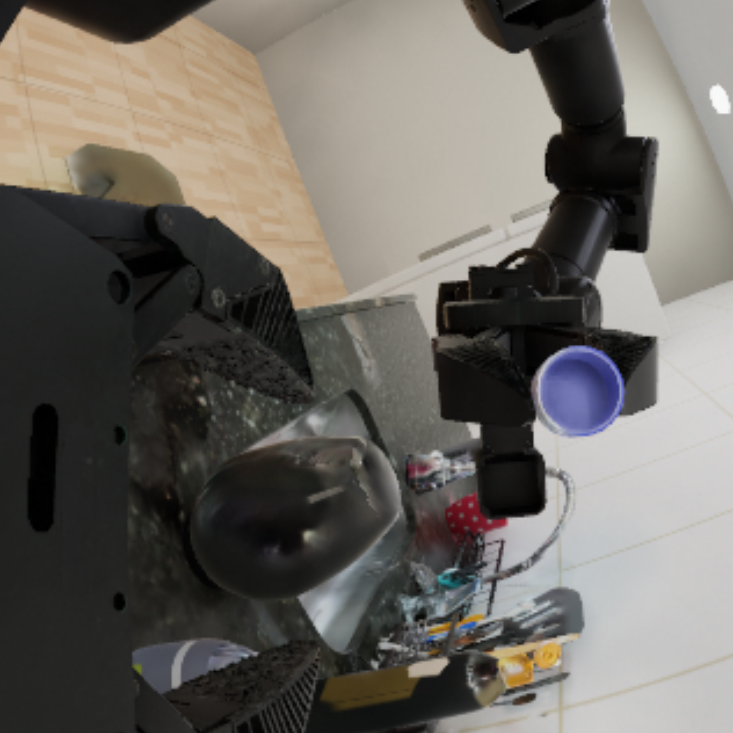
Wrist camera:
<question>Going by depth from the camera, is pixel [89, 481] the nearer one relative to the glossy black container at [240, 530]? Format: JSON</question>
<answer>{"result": true}</answer>
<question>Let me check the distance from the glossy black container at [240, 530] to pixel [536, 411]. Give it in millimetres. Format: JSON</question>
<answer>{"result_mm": 326}</answer>
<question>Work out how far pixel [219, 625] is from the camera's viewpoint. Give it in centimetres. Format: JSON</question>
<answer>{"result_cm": 49}</answer>
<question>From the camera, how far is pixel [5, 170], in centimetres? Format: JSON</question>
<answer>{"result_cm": 153}</answer>
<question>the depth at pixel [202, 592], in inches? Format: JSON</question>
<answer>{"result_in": 19}</answer>
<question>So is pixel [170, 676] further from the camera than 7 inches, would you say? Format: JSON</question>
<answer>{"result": true}</answer>
